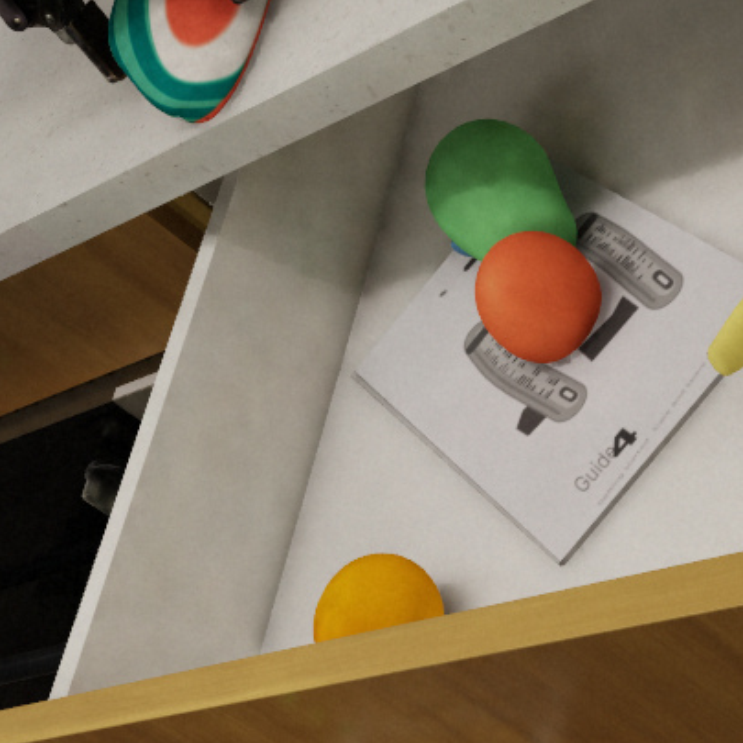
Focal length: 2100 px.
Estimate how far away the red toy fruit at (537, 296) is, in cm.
88.4
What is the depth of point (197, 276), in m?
1.018
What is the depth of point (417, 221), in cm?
107.3
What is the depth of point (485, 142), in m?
0.963
